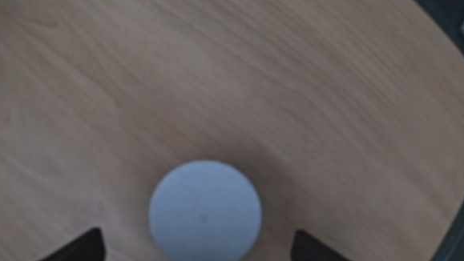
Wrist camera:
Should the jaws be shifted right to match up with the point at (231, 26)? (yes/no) Yes.
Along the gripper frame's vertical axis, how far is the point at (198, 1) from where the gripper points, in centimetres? 9.0 cm up.
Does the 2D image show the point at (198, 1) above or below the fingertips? Above.
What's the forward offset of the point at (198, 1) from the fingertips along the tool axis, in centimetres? Approx. 10.0 cm.
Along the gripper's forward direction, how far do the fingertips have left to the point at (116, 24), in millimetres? Approx. 93 mm.
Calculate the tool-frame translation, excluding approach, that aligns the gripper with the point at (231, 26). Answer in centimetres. 1.9 cm right, 7.5 cm up.
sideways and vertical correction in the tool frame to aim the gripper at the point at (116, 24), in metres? 0.048 m left, 0.079 m up.
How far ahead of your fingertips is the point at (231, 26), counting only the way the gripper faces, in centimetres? Approx. 9.2 cm.
